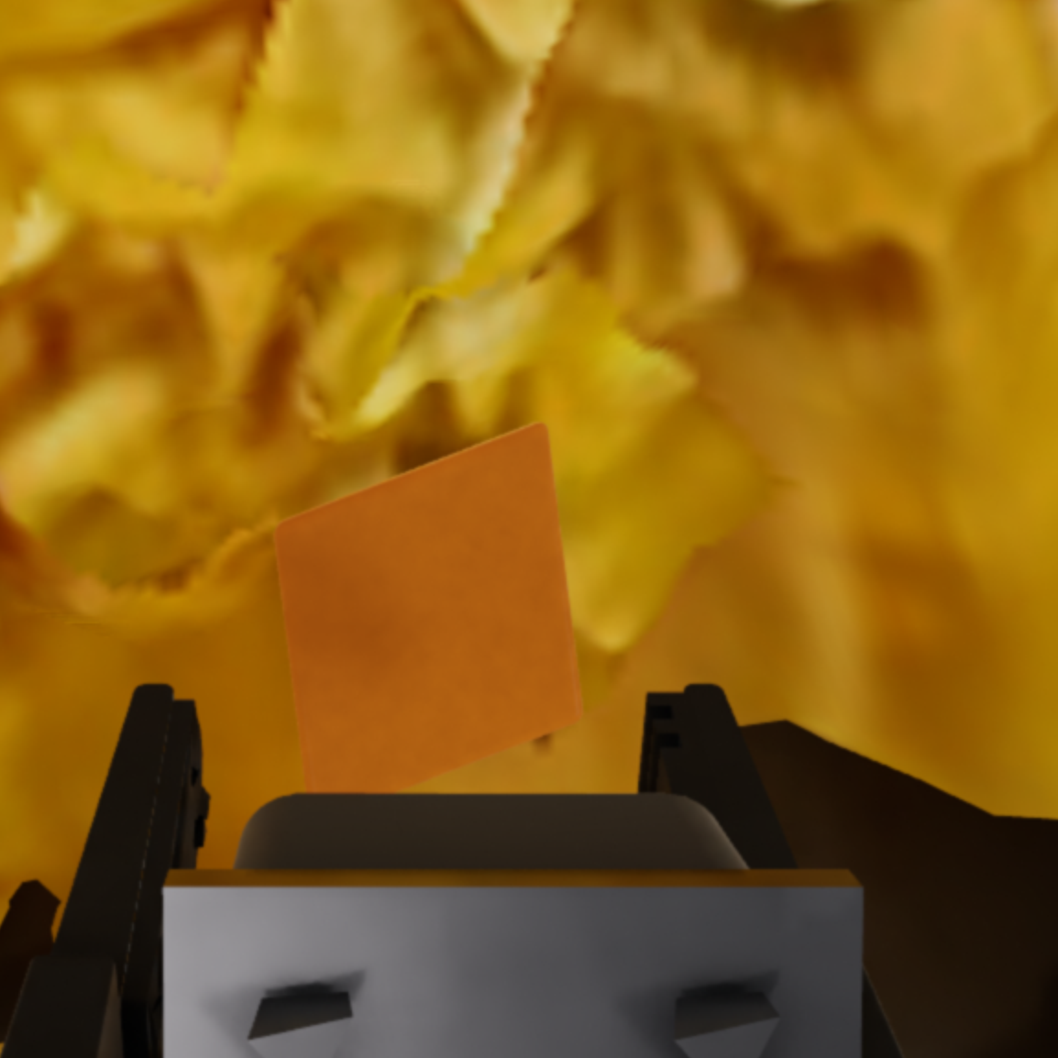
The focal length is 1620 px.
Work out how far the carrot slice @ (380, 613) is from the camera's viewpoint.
18.1 cm

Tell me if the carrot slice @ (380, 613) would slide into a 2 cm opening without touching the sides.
No

